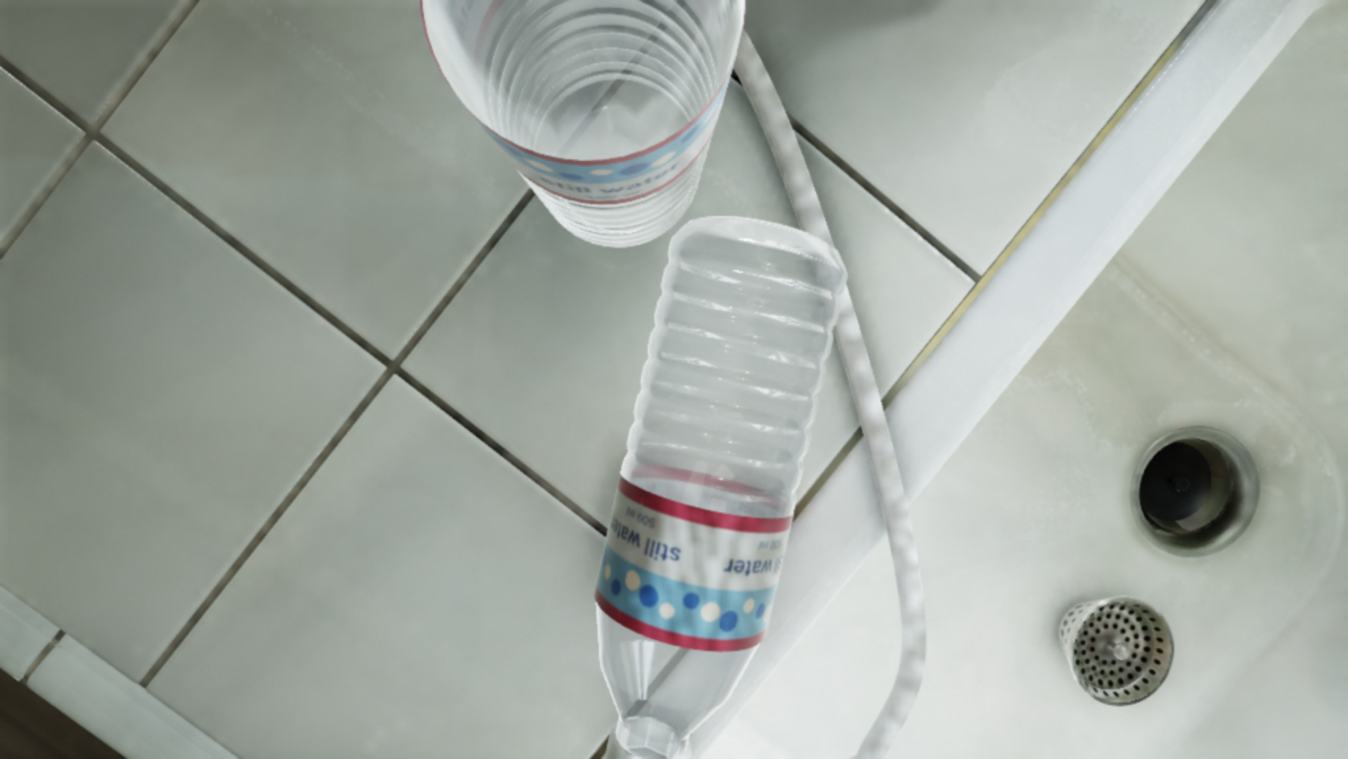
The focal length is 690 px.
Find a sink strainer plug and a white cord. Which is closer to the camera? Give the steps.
Sink strainer plug: at (1127, 631), depth: about 52.2 cm
White cord: at (889, 484), depth: about 26.7 cm
Comparison: 26.7 < 52.2
Answer: white cord
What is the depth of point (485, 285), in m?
0.269
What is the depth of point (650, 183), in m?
0.166
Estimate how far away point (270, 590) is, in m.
0.273
